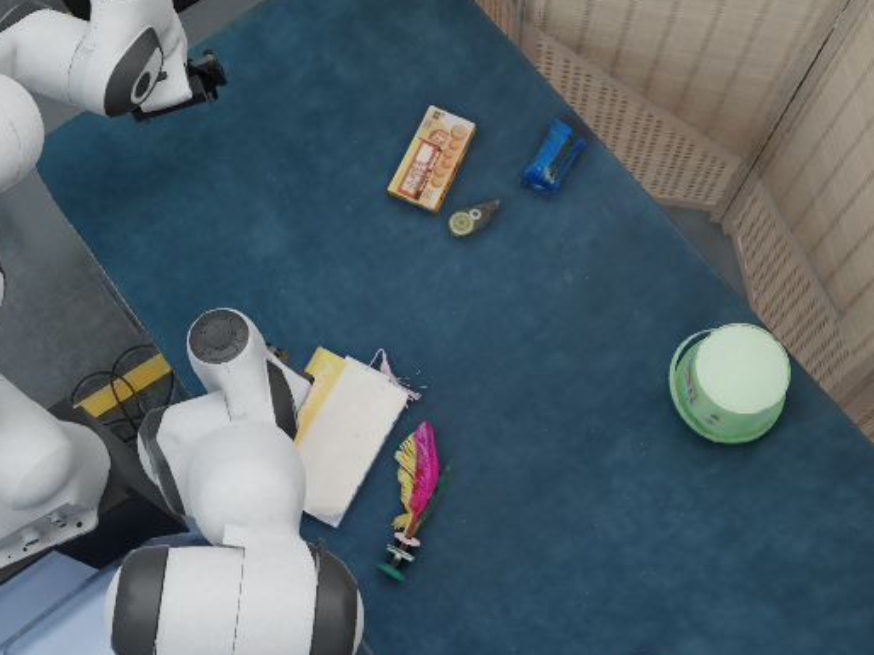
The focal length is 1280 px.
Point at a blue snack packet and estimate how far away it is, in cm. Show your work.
Pixel: (544, 170)
Endpoints: (535, 188), (571, 129)
Apparent size = sqrt((571 - 535)^2 + (188 - 129)^2) = 69 px
Physical size ≈ 10.4 cm
Distance from the camera = focal length * physical size / apparent size = 1280 * 10.4 / 69 = 192.9 cm
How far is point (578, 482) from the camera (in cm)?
173.9
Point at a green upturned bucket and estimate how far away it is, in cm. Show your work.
Pixel: (740, 387)
Endpoints: (669, 383), (788, 383)
Apparent size = 788 - 669 = 119 px
Physical size ≈ 15.4 cm
Distance from the camera = focal length * physical size / apparent size = 1280 * 15.4 / 119 = 165.6 cm
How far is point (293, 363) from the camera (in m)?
1.810
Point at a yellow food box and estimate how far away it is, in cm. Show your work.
Pixel: (439, 140)
Endpoints: (411, 203), (453, 113)
Apparent size = sqrt((453 - 411)^2 + (203 - 113)^2) = 99 px
Physical size ≈ 15.4 cm
Distance from the camera = focal length * physical size / apparent size = 1280 * 15.4 / 99 = 199.1 cm
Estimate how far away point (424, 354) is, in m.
1.807
